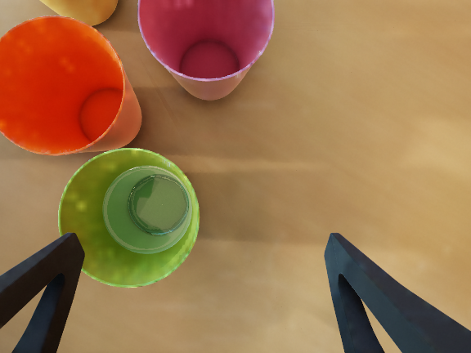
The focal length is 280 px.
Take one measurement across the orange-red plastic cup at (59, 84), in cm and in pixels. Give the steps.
True size ≈ 7.8 cm
Edge pixels: (52, 15), (67, 154)
Size in the image = sqrt((67 - 52)^2 + (154 - 15)^2) = 140 px
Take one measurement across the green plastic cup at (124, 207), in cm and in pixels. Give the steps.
True size ≈ 7.7 cm
Edge pixels: (94, 157), (166, 276)
Size in the image = sqrt((166 - 94)^2 + (276 - 157)^2) = 139 px
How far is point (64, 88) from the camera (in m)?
0.209
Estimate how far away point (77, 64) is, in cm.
19.7
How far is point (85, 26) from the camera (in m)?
0.156
